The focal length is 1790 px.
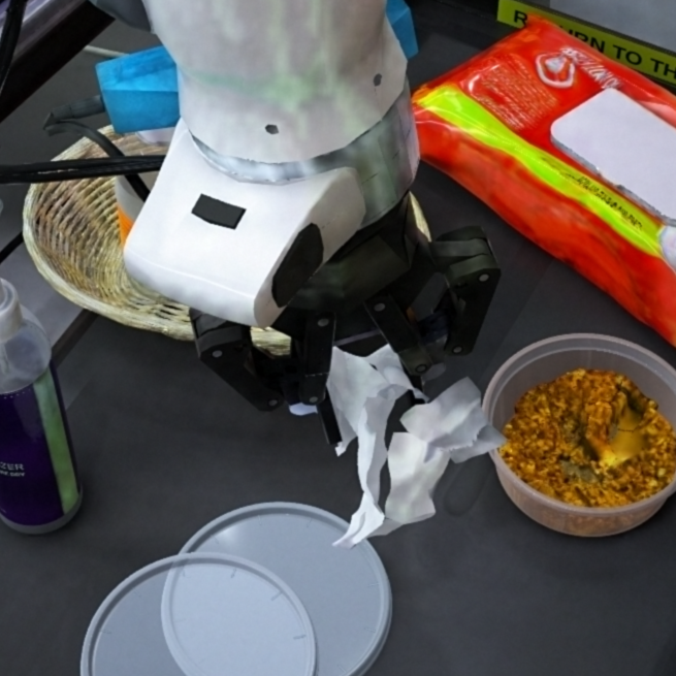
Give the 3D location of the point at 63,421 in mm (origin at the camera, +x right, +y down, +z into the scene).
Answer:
(-139, 42, 904)

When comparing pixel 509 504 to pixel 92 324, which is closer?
pixel 509 504

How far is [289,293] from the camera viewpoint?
0.665m

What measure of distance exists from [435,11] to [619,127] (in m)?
0.193

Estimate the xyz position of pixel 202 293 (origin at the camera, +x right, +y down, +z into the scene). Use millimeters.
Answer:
(-50, -16, 658)

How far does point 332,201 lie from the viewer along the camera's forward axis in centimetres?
66.3

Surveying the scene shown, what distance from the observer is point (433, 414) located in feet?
2.576

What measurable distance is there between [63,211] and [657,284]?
1.138 feet

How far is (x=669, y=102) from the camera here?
1086 mm

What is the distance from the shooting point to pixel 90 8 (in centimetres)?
123.0

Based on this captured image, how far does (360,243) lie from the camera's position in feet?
2.332

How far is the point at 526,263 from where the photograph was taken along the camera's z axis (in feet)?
3.506

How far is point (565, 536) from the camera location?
3.127 feet

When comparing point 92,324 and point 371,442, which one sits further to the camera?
point 92,324

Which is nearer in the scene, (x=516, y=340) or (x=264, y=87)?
(x=264, y=87)

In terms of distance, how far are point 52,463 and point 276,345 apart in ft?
0.461

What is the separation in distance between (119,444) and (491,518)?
21.0cm
